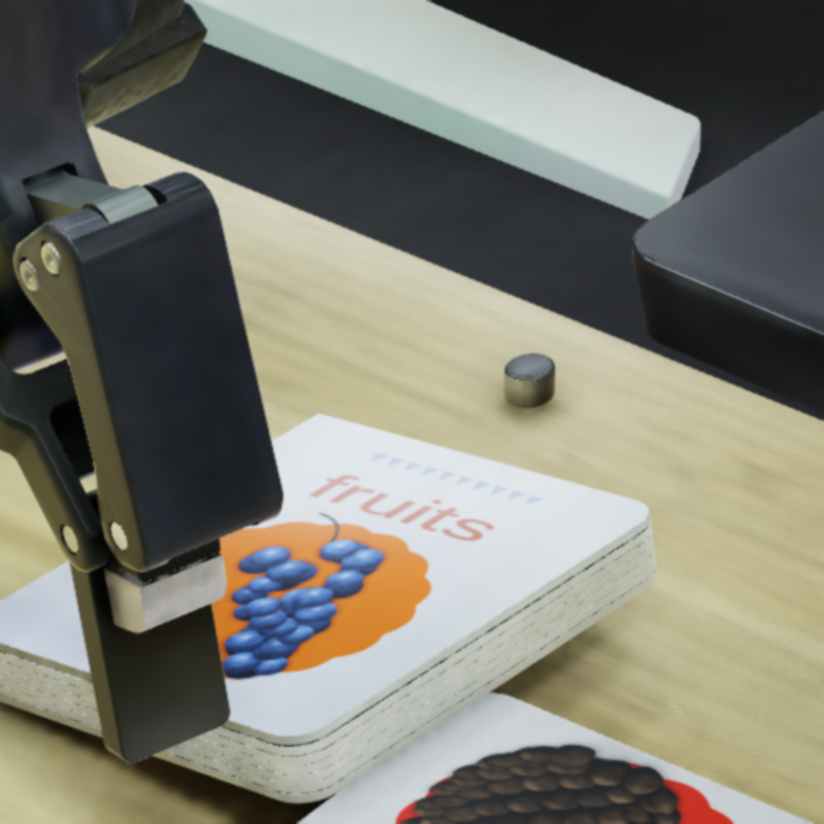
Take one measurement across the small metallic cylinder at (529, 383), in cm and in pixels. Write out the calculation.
Actual size ≈ 1.2 cm
Edge pixels: (529, 353), (529, 408)
Size in pixels = 408 − 353 = 55 px
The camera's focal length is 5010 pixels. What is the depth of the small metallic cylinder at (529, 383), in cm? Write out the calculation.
Distance = focal length × actual size ÷ size in pixels = 5010 × 1.2 ÷ 55 = 109.3 cm
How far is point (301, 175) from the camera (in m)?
2.64
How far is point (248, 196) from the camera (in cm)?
107.8
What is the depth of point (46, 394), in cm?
82.2
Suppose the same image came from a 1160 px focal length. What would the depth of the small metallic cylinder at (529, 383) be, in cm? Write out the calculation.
Distance = focal length × actual size ÷ size in pixels = 1160 × 1.2 ÷ 55 = 25.3 cm
